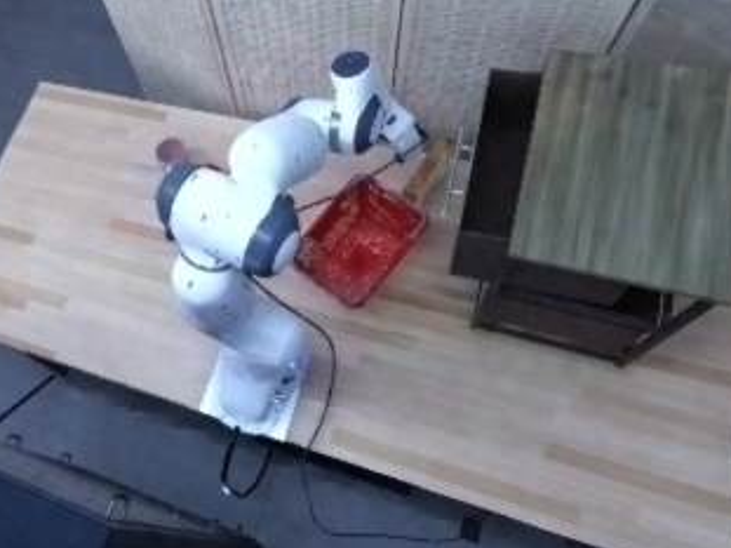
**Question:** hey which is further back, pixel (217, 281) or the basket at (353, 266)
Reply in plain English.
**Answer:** The basket at (353, 266) is deeper.

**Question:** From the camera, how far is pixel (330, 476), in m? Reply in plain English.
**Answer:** Close to 2.24 metres.

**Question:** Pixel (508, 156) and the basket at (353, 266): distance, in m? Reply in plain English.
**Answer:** About 0.42 metres, straight-line.

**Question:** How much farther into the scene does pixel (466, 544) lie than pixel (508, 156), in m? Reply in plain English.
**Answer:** 0.72 metres.

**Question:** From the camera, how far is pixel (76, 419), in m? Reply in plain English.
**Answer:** Close to 2.26 metres.

